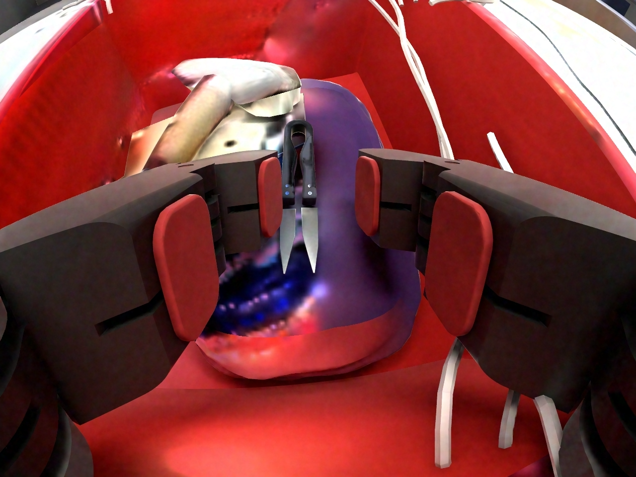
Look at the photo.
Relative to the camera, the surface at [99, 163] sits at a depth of 18.2 centimetres.
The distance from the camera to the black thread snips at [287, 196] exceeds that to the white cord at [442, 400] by 10.8 centimetres.
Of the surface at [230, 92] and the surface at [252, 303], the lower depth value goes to the surface at [252, 303].
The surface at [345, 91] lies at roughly 24.9 centimetres from the camera.
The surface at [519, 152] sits 13.0 centimetres from the camera.
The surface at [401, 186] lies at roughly 11.8 centimetres from the camera.
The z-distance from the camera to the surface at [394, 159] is 11.6 centimetres.
